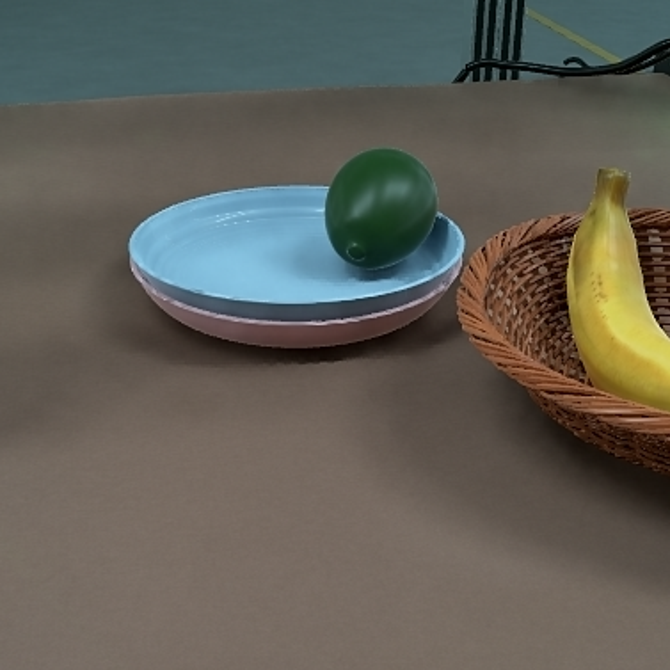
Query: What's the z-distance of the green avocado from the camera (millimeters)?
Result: 650
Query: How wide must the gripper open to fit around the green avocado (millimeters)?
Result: 75
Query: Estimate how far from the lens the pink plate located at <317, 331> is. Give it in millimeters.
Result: 596
